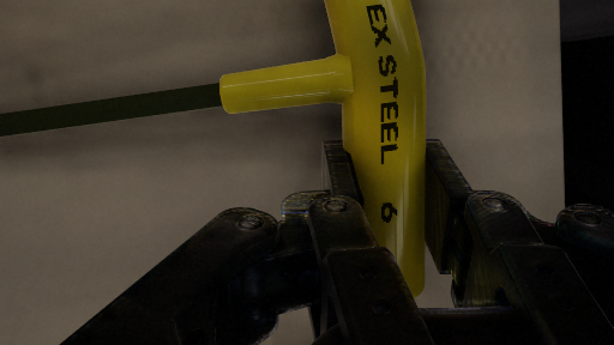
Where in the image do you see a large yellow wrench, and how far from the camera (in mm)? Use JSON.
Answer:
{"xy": [390, 65], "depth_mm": 152}

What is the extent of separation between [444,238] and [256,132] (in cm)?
7.2

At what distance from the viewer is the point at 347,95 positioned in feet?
0.515

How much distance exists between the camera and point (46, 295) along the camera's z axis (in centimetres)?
19.4

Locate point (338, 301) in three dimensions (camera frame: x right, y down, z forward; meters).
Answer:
(0.005, 0.020, 0.093)

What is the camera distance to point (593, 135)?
896 millimetres

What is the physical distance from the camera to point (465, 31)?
0.596ft

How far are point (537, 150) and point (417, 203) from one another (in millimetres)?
61

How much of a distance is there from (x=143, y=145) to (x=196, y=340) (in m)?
0.092

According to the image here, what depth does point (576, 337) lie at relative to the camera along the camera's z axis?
85 mm

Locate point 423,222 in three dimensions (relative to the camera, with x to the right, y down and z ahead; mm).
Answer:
(32, 13, 158)

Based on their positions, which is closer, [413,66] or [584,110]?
[413,66]

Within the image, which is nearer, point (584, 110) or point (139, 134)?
point (139, 134)

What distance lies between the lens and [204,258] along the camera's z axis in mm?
109

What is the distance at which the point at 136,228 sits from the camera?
190 millimetres

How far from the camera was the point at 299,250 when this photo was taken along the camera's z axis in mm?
121

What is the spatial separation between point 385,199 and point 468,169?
2.01 inches

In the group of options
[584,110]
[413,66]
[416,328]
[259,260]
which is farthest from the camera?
[584,110]
